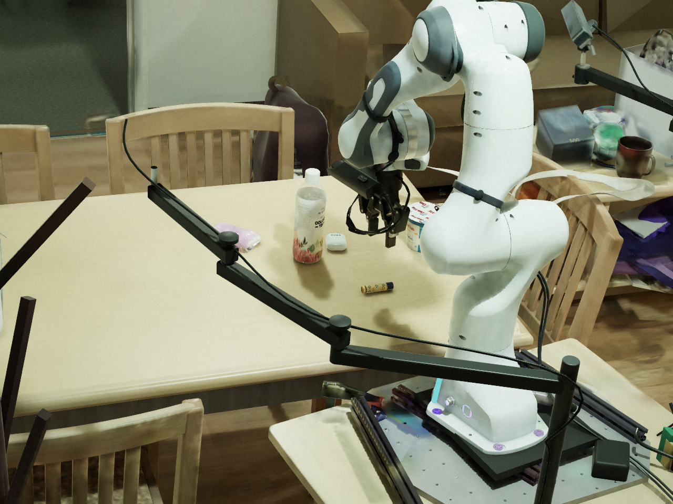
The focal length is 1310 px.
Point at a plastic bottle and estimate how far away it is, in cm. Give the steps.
Location: (307, 202)
Edges: (294, 221), (324, 223)
Size in the image = √((324 - 294)² + (223 - 221)²) = 30 px
Actual size ≈ 6.4 cm
Depth = focal length × actual size / size in the image = 1310 × 6.4 / 30 = 279.5 cm
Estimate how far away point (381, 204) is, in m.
2.62
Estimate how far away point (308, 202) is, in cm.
275.3
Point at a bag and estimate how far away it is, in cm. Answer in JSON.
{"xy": [631, 192], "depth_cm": 297.9}
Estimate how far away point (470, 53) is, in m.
2.06
